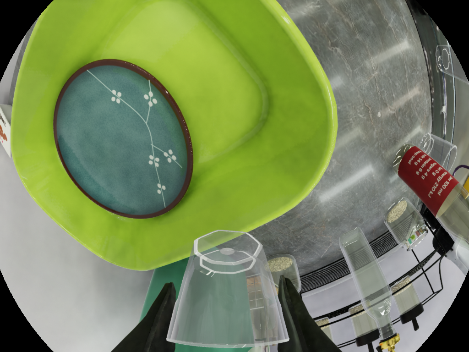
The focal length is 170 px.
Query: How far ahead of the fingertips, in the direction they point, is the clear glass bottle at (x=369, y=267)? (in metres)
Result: Approximately 0.098 m
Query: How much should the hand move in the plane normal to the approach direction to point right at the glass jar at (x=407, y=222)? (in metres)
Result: Right by 0.347 m, down by 0.050 m
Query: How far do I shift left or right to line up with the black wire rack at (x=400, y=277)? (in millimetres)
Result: Right by 371 mm
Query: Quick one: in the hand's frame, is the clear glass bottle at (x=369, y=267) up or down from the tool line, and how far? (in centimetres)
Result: Down by 12.3 cm
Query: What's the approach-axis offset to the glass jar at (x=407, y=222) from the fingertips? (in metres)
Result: Approximately 0.114 m
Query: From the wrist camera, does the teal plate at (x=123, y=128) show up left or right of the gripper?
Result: Left
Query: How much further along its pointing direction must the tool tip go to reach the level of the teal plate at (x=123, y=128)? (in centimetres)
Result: Approximately 10.9 cm
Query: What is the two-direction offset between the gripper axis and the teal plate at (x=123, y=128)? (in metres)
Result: Left by 0.123 m, up by 0.105 m
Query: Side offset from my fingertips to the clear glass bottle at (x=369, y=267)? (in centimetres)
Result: Right by 25.1 cm
